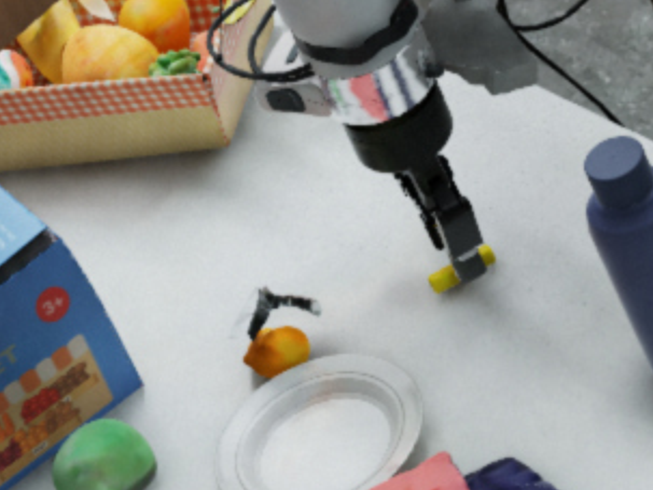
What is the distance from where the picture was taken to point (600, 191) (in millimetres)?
3018

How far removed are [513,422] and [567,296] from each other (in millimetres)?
121

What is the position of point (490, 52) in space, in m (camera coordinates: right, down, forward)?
(0.116, -0.135, 3.152)

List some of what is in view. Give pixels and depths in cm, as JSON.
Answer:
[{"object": "white plate", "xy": [324, 404], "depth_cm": 324.5}, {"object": "green toy", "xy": [93, 480], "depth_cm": 322.2}]

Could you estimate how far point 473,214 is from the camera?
10.445 ft

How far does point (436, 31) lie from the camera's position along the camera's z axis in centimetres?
318.2

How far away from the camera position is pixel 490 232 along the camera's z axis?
3.317 meters

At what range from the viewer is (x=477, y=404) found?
319.3 cm

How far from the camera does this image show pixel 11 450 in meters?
3.287

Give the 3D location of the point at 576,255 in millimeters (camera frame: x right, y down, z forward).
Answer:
(183, 8, 3266)

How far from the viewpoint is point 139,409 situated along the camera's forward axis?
3.317 meters

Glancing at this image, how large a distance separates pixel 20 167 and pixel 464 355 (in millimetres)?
497

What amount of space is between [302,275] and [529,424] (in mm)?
274

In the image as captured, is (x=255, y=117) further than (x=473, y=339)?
Yes

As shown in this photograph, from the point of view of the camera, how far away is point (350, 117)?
10.309ft

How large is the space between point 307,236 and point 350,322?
11.1 centimetres
